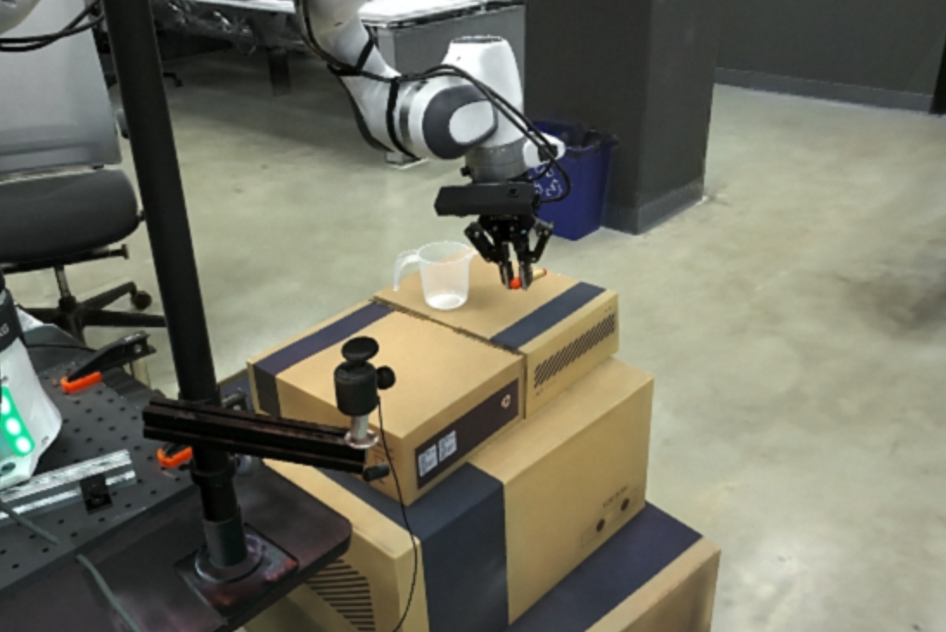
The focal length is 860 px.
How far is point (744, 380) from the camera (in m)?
2.480
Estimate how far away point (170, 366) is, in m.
2.622
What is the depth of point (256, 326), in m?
2.839
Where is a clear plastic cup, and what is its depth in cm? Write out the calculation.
Pixel: (450, 269)
Edge pixels: (425, 302), (440, 242)
Apparent span = sqrt((440 - 425)**2 + (302 - 242)**2) = 62 px
Physical span ~ 10.0 cm
Distance from the camera = focal length * physical span / apparent span = 860 * 10.0 / 62 = 138.7 cm
